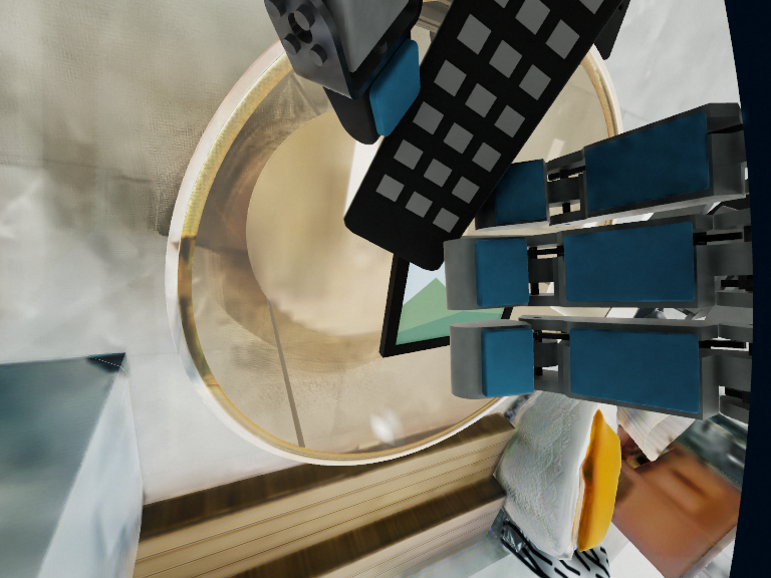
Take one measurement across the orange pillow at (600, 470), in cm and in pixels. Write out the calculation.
Real span: about 51.0 cm
Edge pixels: (587, 549), (608, 425)
Span in the image = sqrt((608 - 587)^2 + (549 - 425)^2) = 126 px
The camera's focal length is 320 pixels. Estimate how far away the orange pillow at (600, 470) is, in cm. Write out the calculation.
Depth = focal length * real span / span in the image = 320 * 51.0 / 126 = 129.5 cm
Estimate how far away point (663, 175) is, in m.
0.099
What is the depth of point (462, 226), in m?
0.127
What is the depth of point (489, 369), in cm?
10.5
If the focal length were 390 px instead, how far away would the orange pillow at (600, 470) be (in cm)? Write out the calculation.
Depth = focal length * real span / span in the image = 390 * 51.0 / 126 = 157.9 cm
